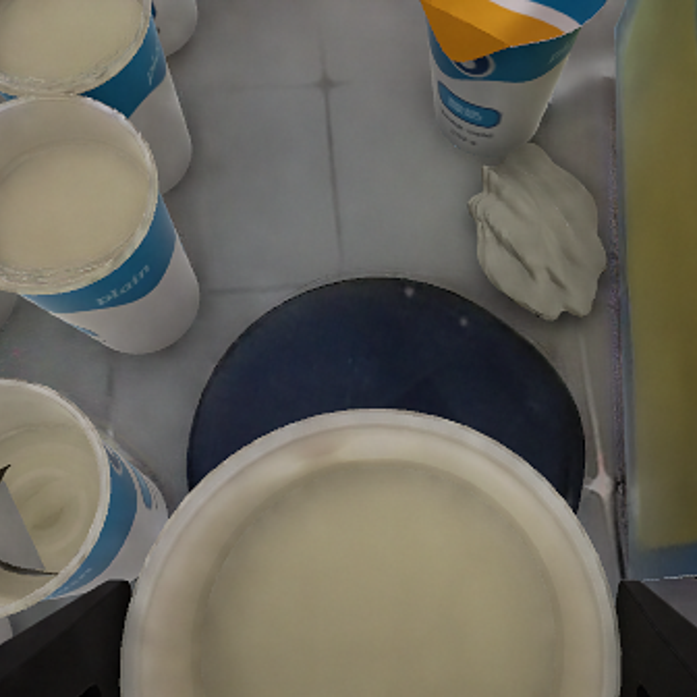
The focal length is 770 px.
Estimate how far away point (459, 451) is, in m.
0.119
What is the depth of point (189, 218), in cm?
34.1
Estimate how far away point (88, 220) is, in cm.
26.5
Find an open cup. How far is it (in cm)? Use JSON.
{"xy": [1, 214], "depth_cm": 26.5}
